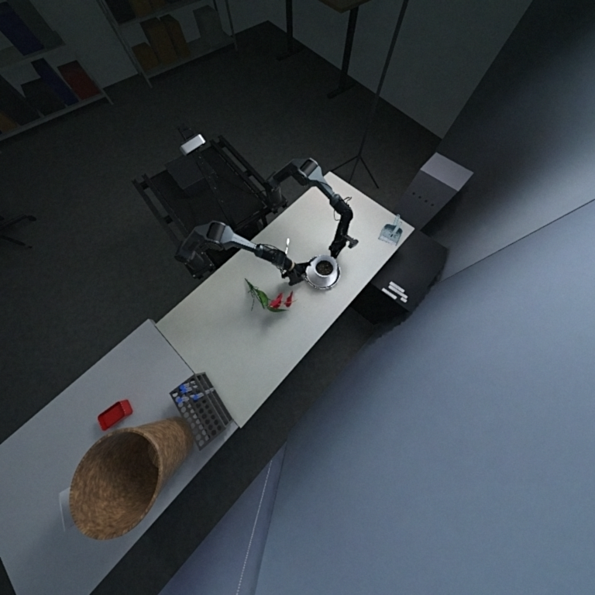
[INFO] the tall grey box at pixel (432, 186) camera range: 1.21 metres
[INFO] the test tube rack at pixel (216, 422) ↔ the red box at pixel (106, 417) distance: 0.48 metres
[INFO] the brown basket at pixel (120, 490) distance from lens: 0.63 metres
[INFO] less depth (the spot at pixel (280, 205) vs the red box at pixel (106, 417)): The red box at pixel (106, 417)
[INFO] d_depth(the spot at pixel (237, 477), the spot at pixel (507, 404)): 1.04 metres
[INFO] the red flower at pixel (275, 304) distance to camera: 0.82 metres
